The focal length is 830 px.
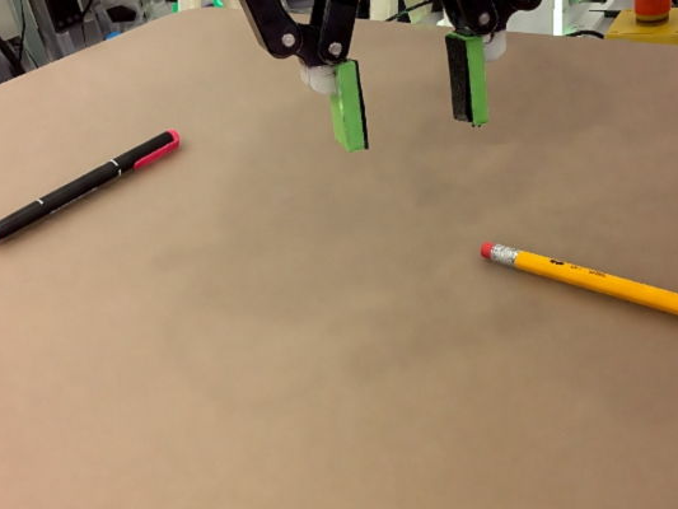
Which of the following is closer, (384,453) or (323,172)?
(384,453)

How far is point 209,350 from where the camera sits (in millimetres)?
332

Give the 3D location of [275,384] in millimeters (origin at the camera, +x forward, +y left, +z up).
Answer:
(307, 24, -48)

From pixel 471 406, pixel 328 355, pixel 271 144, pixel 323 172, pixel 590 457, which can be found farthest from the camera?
pixel 271 144

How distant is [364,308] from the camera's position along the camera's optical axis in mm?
338

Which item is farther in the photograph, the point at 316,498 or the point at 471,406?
the point at 471,406

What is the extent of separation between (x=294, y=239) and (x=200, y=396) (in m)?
0.110

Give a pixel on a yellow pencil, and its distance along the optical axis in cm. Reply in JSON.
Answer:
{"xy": [644, 298], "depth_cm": 30.5}

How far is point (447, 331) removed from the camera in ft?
1.037

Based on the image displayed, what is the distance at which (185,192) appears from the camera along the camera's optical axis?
0.461 metres

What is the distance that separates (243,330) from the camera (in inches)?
13.37

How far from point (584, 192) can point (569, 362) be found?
122mm

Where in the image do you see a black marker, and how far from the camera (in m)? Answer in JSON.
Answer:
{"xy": [103, 172], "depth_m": 0.483}

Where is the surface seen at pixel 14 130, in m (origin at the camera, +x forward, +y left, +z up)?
(0.601, 0.236, 0.090)

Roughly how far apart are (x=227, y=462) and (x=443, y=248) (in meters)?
0.142

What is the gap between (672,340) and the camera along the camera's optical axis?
29.0 cm

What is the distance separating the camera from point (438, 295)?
1.105ft

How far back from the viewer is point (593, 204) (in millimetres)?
376

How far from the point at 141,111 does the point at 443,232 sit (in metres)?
0.297
